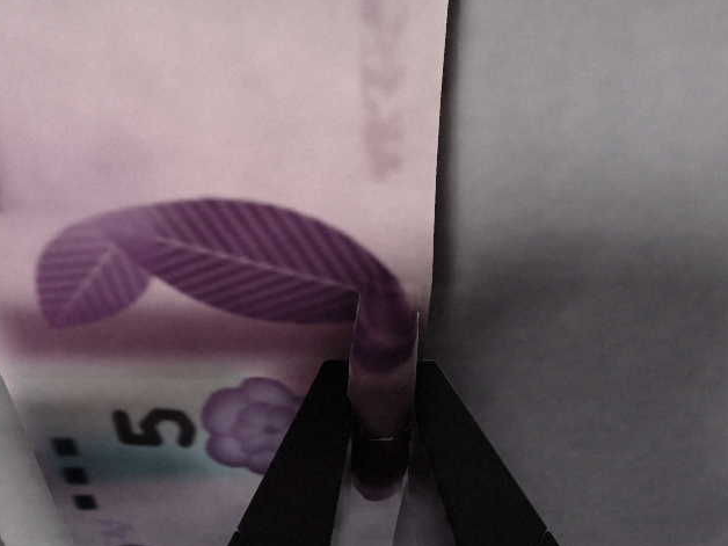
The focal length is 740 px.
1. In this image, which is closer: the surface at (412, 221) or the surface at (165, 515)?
The surface at (412, 221)
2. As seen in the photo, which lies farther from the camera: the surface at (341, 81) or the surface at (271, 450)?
The surface at (271, 450)
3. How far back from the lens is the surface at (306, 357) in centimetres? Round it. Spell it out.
Eleven centimetres
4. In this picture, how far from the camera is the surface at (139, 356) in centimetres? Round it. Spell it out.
Eleven centimetres
